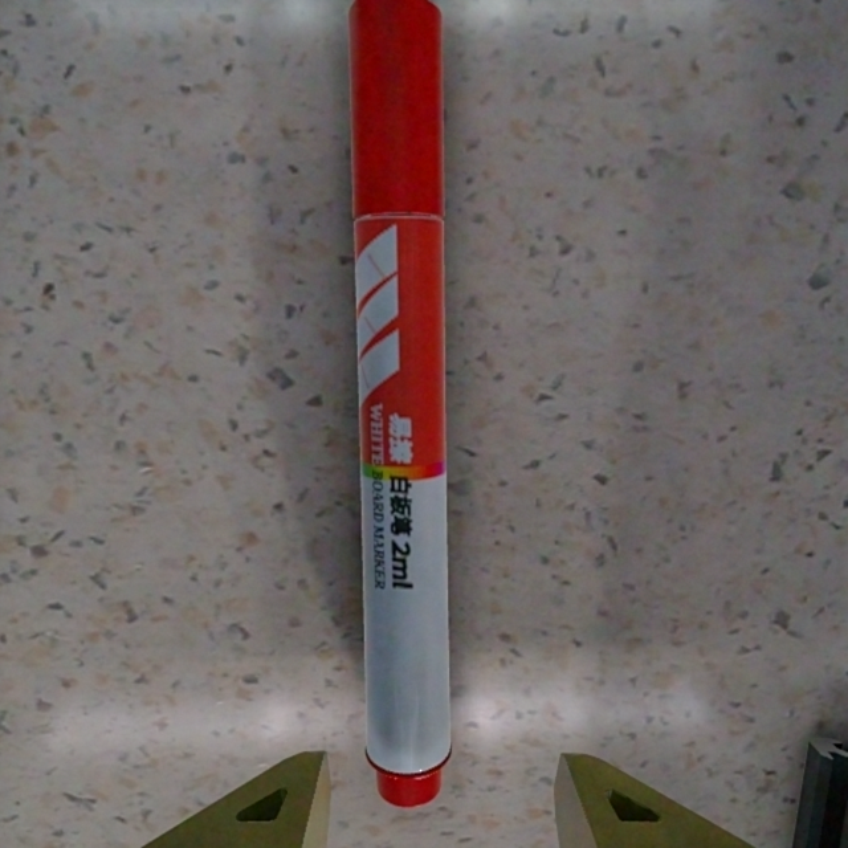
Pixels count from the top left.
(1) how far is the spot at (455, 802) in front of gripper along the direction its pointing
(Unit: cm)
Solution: about 1.8 centimeters
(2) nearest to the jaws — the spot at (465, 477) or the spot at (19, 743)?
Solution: the spot at (465, 477)
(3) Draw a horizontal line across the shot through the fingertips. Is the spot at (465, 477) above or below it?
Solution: above
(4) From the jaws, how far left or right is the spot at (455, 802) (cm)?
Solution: right 0.4 centimeters
